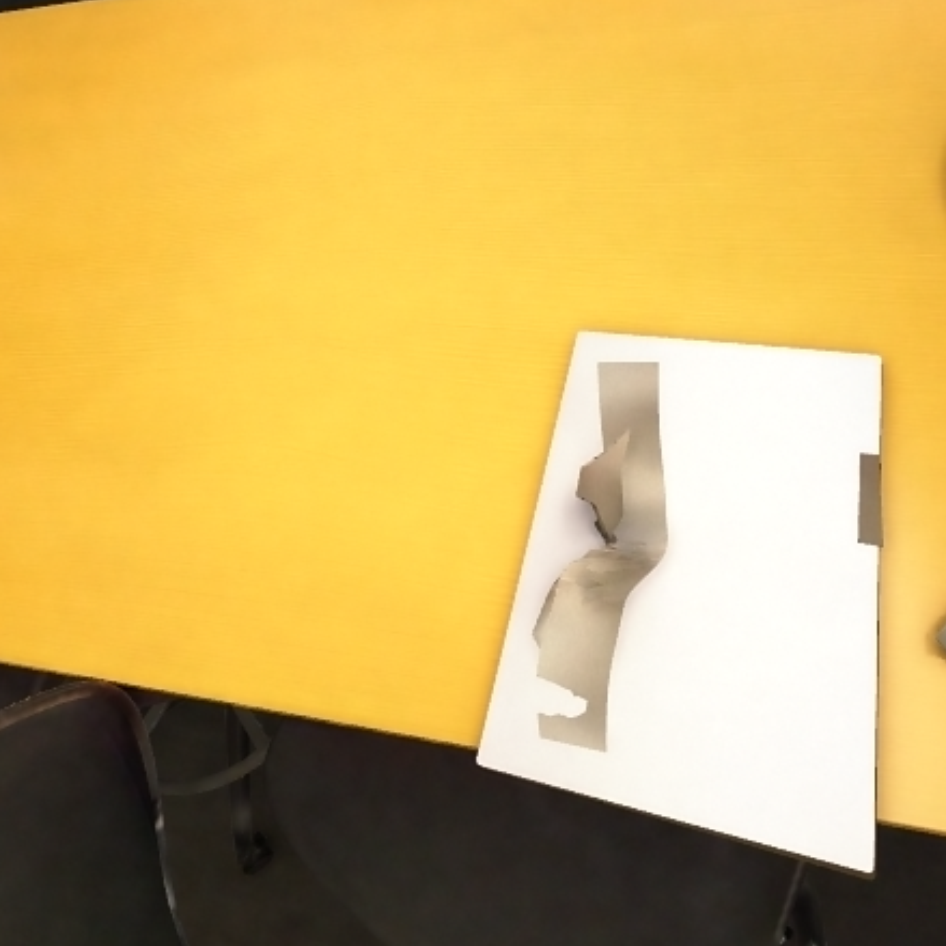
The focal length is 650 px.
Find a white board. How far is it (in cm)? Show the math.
Pixel: (701, 453)
Opposite edges: (674, 822), (786, 347)
Size in pixels = √((786 - 674)² + (822 - 347)²) = 488 px
Real size ≈ 30.0 cm
Distance = focal length × real size / size in pixels = 650 × 30.0 / 488 = 40.0 cm
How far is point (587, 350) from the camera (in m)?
0.477
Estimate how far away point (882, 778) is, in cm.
32.4
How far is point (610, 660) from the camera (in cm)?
36.9
